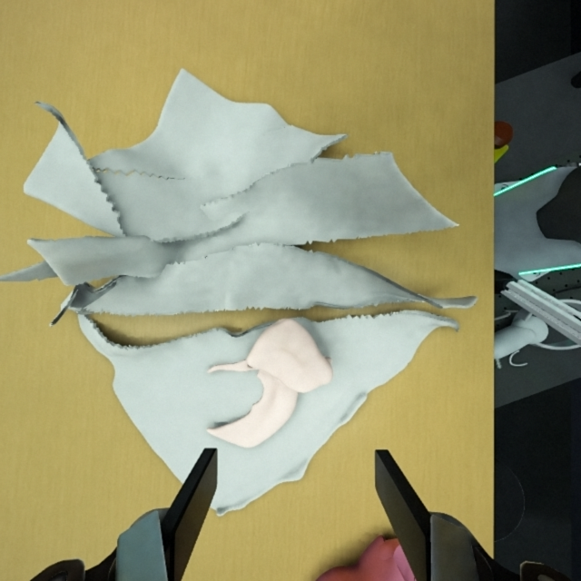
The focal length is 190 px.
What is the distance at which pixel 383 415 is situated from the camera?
243 mm

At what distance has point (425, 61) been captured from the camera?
25.8cm

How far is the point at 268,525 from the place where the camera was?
23.7 centimetres

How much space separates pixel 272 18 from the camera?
0.848 feet

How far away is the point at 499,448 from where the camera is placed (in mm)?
1204

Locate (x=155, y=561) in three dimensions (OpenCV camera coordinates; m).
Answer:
(-0.036, 0.072, 0.049)

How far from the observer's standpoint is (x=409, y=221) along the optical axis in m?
0.17

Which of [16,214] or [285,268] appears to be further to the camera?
[16,214]

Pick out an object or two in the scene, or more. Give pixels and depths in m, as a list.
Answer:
- white rounded cylinder (515, 335): 0.333 m
- jagged off-white sheet (192, 235): 0.220 m

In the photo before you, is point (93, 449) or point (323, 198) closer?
point (323, 198)

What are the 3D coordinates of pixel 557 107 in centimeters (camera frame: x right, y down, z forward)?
(55.9, -38.2, 38.9)

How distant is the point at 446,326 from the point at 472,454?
0.552 ft

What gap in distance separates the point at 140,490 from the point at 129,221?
329 millimetres

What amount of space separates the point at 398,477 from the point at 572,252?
0.40 m

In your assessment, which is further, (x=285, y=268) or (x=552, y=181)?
(x=552, y=181)

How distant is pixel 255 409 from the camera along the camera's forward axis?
0.23m

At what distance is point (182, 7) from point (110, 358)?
486 millimetres

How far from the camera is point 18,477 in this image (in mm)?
237
